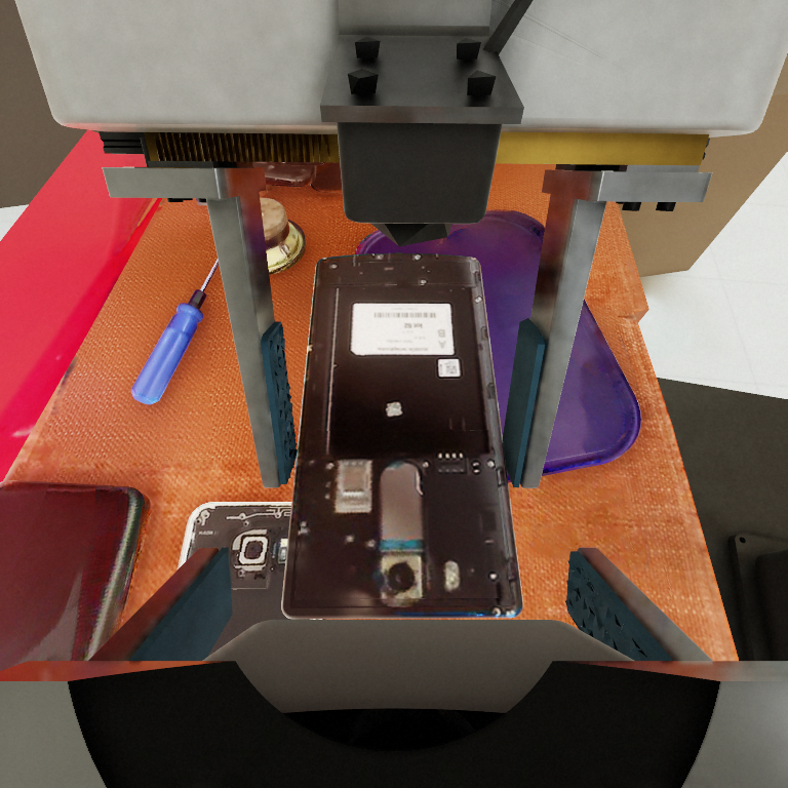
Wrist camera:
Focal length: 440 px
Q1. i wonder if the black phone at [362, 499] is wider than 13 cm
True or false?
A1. False

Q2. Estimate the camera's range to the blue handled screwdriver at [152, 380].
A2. It's 24.7 cm away.

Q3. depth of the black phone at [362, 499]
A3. About 15.1 cm from the camera.

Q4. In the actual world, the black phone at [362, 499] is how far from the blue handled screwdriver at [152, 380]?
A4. They're about 16.5 cm apart.

